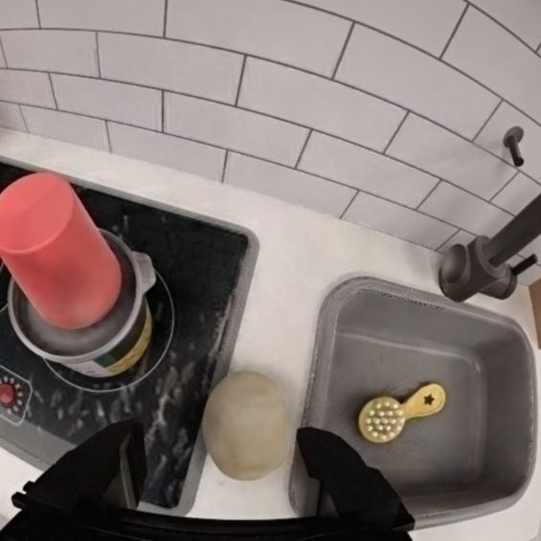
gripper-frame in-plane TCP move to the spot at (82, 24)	93 mm left / 216 mm up
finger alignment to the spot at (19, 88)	181 mm left / 212 mm up
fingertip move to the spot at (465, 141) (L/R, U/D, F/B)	148 mm right / 143 mm up / 51 mm forward
